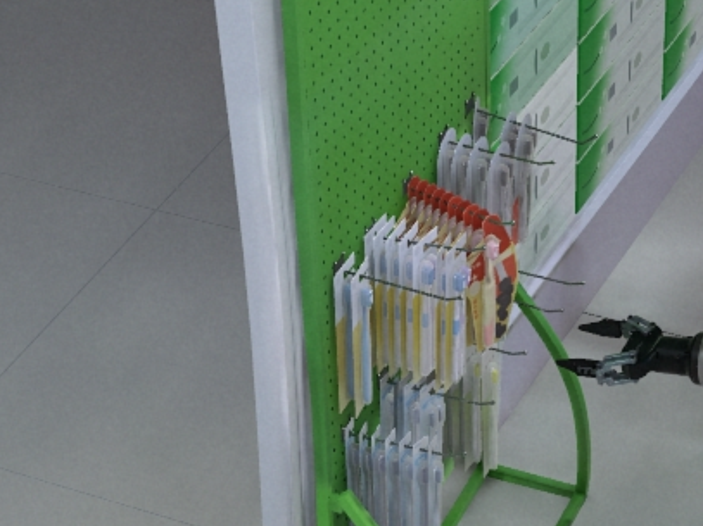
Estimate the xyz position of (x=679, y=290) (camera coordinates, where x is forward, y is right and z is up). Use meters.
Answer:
(4.275, 0.621, -0.052)

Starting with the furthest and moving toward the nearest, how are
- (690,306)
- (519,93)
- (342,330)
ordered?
(690,306)
(519,93)
(342,330)

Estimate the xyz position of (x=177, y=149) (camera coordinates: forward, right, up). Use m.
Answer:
(4.760, -0.367, 0.239)

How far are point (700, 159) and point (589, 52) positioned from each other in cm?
78.8

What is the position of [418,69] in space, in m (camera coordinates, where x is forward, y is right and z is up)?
(3.150, 0.094, 0.269)

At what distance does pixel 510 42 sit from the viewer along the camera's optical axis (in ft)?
11.740

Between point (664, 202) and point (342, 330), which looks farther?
point (664, 202)

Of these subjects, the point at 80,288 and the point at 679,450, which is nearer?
the point at 679,450

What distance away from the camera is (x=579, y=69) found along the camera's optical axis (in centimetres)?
390.2

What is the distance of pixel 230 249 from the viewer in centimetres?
445.4

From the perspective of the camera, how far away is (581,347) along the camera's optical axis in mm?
4147

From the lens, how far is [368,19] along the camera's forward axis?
9.667ft

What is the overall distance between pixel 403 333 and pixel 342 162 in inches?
12.11

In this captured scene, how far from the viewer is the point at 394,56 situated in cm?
305.7

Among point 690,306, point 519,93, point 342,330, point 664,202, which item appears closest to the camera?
point 342,330

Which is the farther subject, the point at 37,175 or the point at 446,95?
the point at 37,175

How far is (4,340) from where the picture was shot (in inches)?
167.12

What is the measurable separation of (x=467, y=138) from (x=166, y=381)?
41.25 inches

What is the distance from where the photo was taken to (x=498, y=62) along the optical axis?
355.3 cm

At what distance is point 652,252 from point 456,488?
2.565 ft

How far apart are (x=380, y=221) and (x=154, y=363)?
1.152 meters

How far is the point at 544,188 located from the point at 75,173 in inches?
48.08

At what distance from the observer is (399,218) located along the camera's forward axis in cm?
320.2
